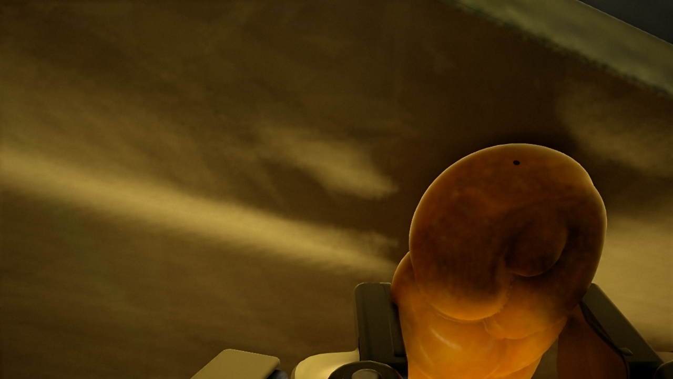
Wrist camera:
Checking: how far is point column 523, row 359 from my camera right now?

approx. 0.163 m

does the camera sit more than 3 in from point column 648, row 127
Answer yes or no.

yes

